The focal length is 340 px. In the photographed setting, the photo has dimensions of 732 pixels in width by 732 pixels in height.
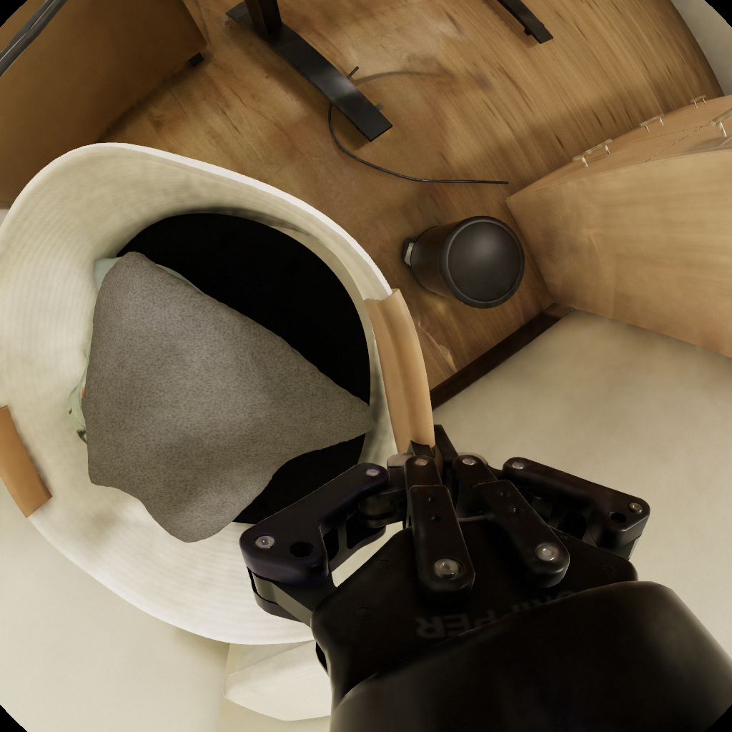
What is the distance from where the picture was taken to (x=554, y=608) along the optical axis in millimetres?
32

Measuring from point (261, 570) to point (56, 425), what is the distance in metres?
0.352

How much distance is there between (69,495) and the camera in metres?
0.256

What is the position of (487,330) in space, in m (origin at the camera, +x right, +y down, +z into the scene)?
(0.380, -0.111, 1.029)

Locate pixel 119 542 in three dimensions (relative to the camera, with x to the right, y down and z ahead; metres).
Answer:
(-0.281, 0.202, 0.285)

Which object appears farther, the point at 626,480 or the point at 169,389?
the point at 626,480

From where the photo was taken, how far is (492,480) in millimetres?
106

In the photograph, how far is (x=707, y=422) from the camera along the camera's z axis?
36.2 centimetres

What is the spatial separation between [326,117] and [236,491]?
95.7 cm

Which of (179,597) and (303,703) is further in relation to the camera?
(303,703)

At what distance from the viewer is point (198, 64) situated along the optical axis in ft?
2.205

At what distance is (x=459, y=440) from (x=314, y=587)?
2.489ft

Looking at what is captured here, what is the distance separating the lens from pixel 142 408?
213 mm

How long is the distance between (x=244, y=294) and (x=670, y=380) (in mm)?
732

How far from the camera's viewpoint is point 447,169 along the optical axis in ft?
2.839

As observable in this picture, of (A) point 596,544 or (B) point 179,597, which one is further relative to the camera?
(B) point 179,597

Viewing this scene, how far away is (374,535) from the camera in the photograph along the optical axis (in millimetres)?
113
